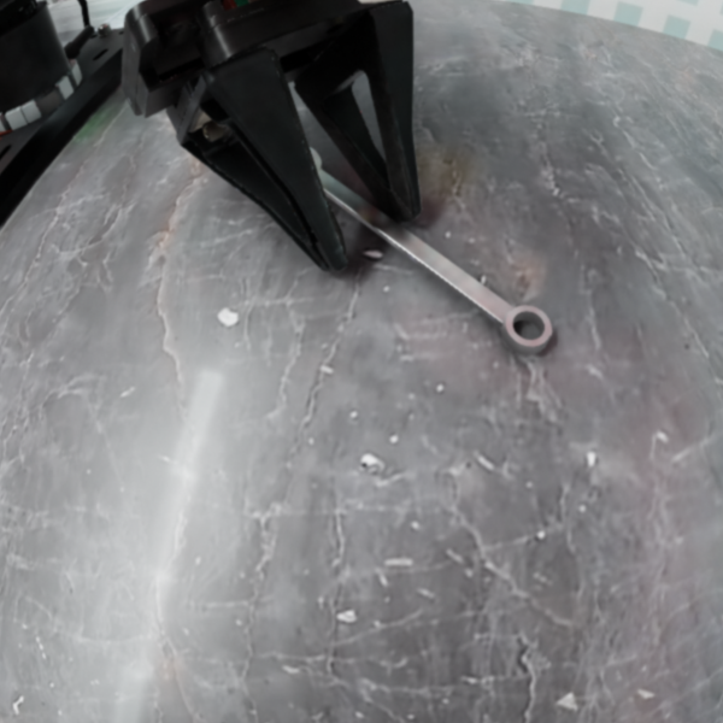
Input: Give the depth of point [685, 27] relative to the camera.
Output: Approx. 0.318 metres.
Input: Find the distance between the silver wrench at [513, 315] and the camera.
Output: Approx. 0.151 metres.
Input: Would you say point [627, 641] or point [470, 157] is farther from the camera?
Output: Point [470, 157].
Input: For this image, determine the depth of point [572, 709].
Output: Approx. 0.100 metres.
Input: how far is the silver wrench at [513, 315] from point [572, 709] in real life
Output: Approx. 0.128 metres.
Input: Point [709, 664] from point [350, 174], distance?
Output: Approx. 0.235 metres.
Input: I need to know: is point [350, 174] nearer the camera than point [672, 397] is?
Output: No.
